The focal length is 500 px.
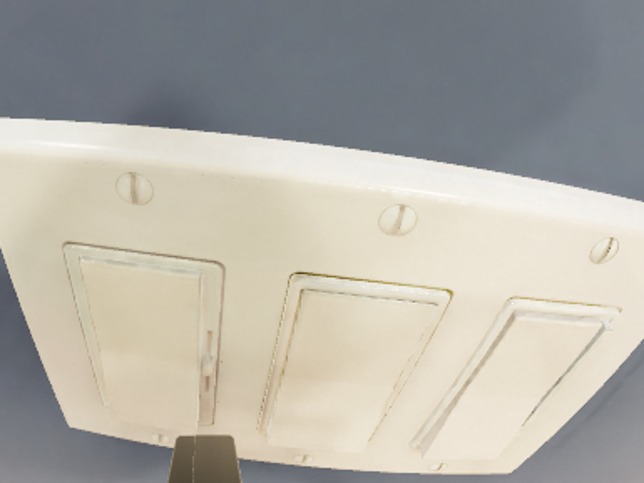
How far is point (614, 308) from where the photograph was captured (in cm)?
10.4

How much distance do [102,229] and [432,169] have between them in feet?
0.201

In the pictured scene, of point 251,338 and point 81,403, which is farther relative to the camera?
point 81,403

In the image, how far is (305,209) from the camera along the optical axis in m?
0.085

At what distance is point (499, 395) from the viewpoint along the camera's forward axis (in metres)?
0.121

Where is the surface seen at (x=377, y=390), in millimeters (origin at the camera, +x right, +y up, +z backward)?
(14, -36, -119)

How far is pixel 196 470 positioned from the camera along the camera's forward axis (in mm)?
72

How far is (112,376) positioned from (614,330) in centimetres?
12.7

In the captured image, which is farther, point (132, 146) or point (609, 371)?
point (609, 371)

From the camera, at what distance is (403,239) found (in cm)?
9.0

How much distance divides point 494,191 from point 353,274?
3.1 cm

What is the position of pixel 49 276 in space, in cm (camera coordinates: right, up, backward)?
(-5.8, -0.8, -9.6)

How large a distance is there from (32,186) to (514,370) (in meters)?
0.113

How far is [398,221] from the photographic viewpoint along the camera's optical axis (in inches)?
3.40

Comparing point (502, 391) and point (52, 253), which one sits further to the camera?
point (502, 391)

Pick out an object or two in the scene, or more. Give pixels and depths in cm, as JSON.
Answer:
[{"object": "light switch rocker", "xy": [144, 299], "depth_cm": 9.8}, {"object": "wall light switch", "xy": [494, 238], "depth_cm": 9.0}]

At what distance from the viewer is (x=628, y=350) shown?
0.378 ft

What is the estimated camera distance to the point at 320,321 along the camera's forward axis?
0.335 feet
